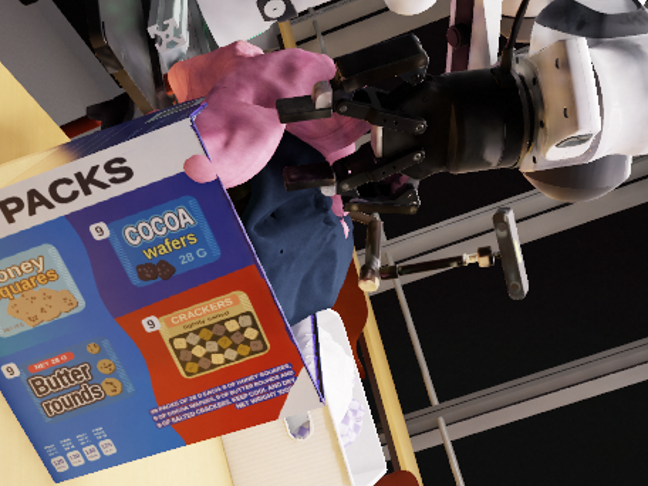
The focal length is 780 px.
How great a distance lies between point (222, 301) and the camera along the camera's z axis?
578 millimetres

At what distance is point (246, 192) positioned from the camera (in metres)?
0.659

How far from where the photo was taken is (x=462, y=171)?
570 millimetres

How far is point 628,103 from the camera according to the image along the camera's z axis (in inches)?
21.71

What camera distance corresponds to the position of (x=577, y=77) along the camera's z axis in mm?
497

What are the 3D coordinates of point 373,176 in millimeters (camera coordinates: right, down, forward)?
(36, -49, 574)

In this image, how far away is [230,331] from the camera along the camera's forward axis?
589 mm

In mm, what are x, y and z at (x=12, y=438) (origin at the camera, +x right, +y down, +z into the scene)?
(-241, 151, 601)

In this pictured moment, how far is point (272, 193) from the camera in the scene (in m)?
0.604

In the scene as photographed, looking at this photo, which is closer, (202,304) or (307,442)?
(202,304)

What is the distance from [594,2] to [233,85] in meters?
0.296

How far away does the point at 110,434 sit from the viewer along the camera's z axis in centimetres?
62.2

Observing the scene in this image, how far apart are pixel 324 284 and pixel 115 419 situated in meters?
0.208

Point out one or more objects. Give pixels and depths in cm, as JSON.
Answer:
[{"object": "blue snack box", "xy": [81, 336], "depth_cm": 58.8}]

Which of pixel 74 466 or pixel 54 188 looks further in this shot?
pixel 74 466

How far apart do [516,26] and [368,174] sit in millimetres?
145

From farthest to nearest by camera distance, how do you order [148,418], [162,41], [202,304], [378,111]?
1. [162,41]
2. [148,418]
3. [202,304]
4. [378,111]

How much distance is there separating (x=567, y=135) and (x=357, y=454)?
39.22 inches
